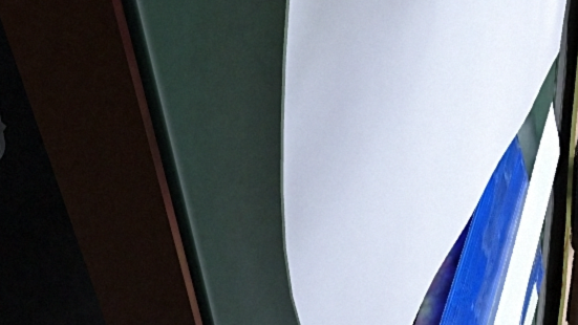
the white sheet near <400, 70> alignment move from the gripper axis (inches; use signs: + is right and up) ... [-0.3, -1.5]
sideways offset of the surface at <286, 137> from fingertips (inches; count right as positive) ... -0.9
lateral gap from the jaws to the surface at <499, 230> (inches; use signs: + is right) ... 0.8
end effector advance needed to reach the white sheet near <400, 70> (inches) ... 3.0
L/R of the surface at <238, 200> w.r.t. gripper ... left
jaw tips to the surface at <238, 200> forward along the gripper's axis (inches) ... 1.7
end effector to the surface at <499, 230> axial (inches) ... 6.8
